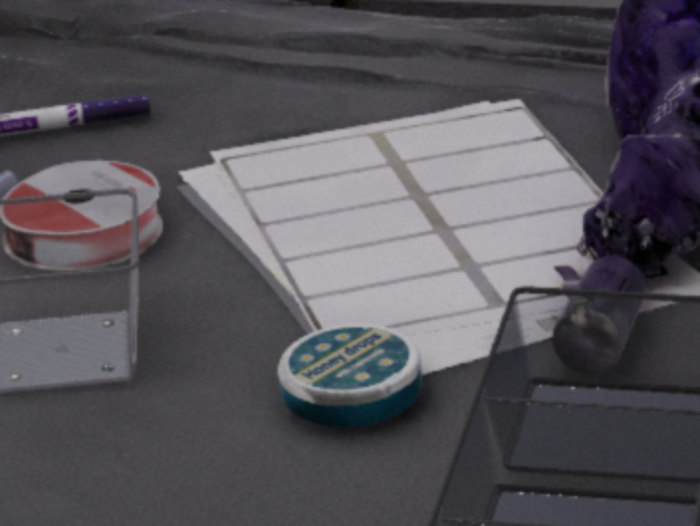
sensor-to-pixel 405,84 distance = 183 centimeters
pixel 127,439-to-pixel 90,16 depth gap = 50 centimeters
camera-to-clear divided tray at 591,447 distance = 135 centimeters
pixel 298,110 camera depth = 181 centimeters
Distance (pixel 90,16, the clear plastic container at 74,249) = 44 centimeters
